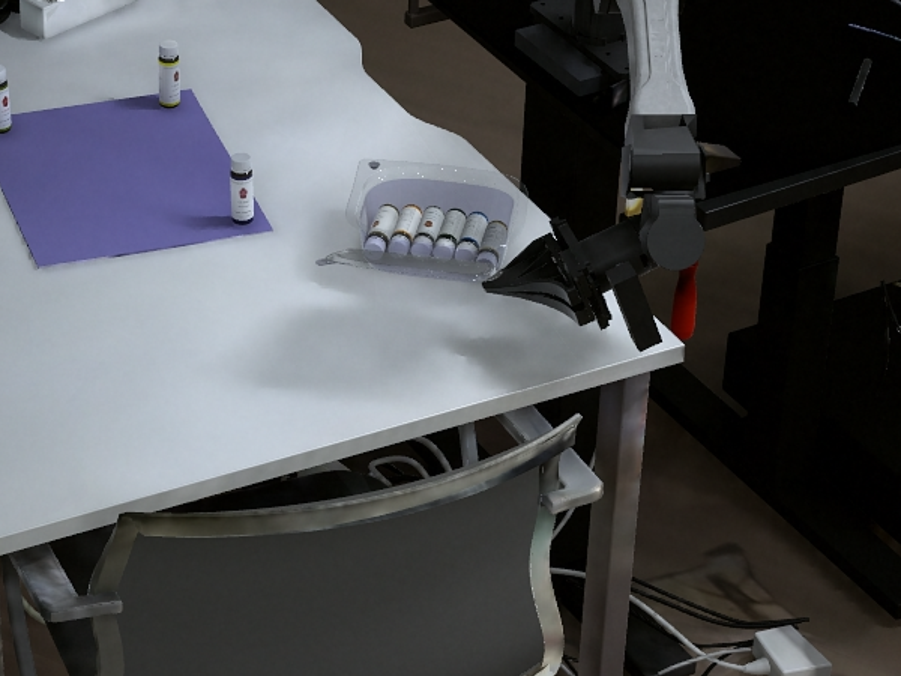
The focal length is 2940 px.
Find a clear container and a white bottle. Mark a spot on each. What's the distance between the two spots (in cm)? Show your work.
Clear container: pixel (382, 187), depth ≈ 315.4 cm
White bottle: pixel (244, 200), depth ≈ 314.4 cm
Difference in the image plane ≈ 14.9 cm
Depth difference = 315.4 − 314.4 = 1.0 cm
Total distance = √(difference in the image plane² + depth difference²) = √(14.9² + 1.0²) = 14.9 cm
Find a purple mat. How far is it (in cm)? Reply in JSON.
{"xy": [104, 156], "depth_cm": 328.0}
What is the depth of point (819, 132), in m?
3.31
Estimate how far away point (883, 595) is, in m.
3.80
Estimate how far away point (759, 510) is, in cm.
400.9
